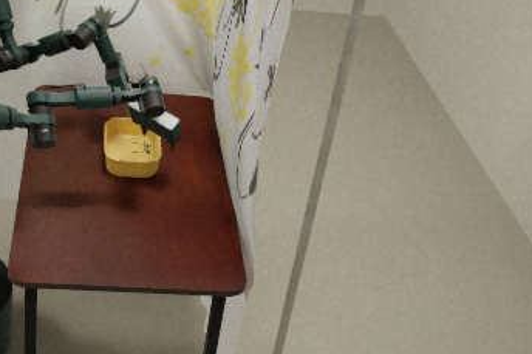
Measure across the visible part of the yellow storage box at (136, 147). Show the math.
Real span ≈ 17.1 cm
Edges: (105, 146), (160, 149)
Apparent span = √((160 − 105)² + (149 − 146)²) = 55 px
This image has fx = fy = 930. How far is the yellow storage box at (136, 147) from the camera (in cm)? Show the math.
Distance = focal length × real span / apparent span = 930 × 17.1 / 55 = 289.1 cm
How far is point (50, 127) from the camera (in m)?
2.31
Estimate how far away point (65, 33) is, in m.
2.66
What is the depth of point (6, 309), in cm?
290.3
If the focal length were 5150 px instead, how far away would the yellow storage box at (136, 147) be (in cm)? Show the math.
Distance = focal length × real span / apparent span = 5150 × 17.1 / 55 = 1601.2 cm
